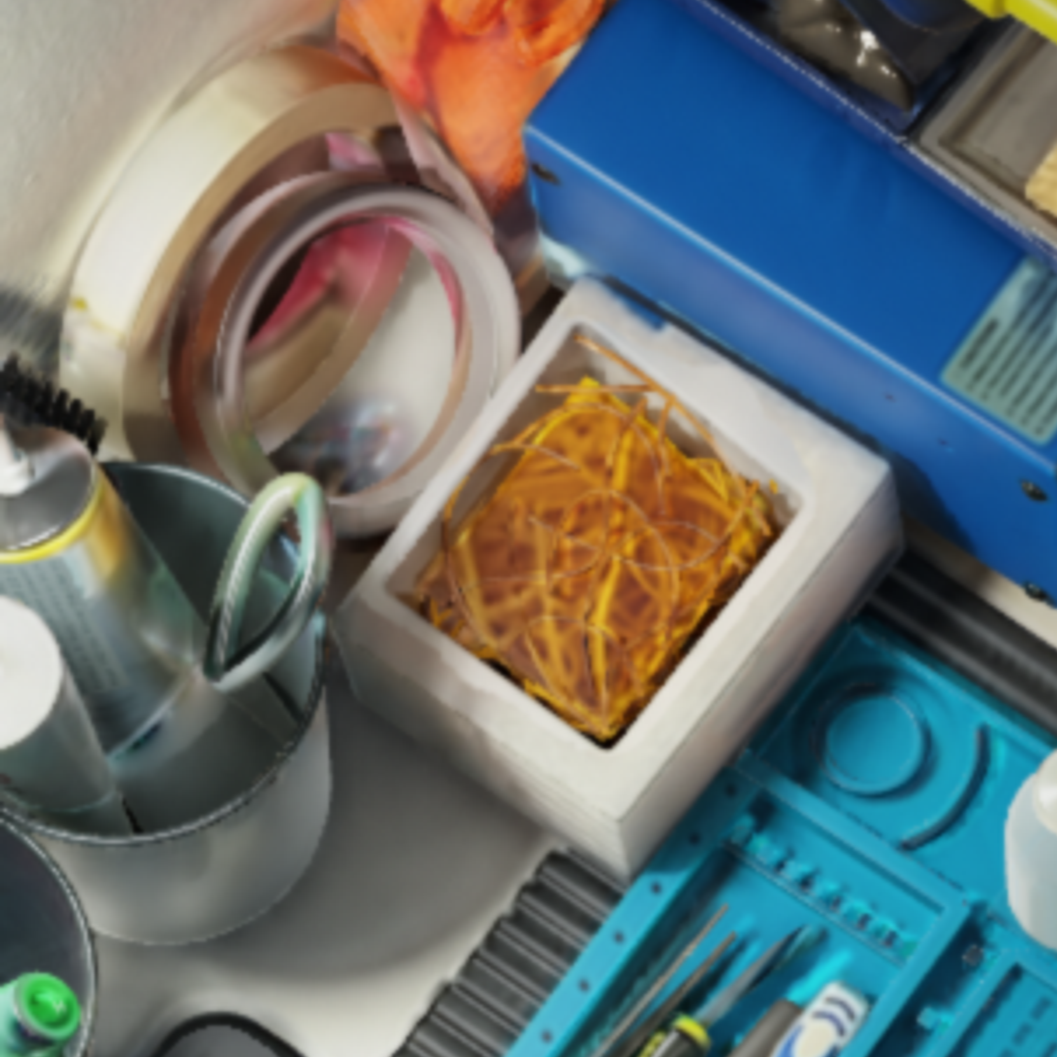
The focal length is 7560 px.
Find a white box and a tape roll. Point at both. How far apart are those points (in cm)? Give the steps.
White box: at (684, 743), depth: about 187.2 cm
Tape roll: at (456, 225), depth: about 190.8 cm
Gap across the image: about 14.3 cm
Depth gap = 190.8 - 187.2 = 3.6 cm
Straight-line distance = sqrt(gap across the image^2 + depth gap^2) = sqrt(14.3^2 + 3.6^2) = 14.7 cm
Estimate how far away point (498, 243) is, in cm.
191.2
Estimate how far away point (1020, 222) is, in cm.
184.5
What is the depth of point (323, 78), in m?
1.884
